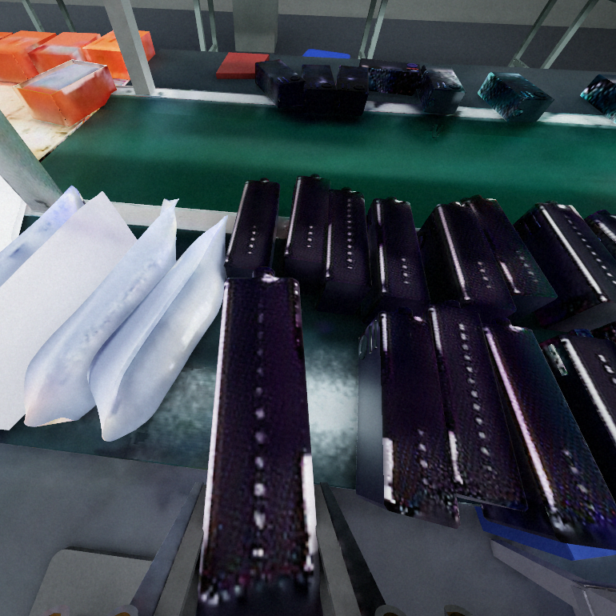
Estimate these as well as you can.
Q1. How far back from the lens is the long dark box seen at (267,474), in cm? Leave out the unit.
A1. 12.4

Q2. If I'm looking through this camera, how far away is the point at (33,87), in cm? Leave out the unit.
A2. 41.5

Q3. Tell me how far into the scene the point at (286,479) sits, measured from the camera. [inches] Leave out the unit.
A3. 4.9

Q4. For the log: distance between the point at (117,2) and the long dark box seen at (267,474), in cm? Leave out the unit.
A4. 81.6

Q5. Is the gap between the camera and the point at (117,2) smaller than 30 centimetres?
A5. Nope.

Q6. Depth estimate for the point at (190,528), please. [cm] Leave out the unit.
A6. 11.4

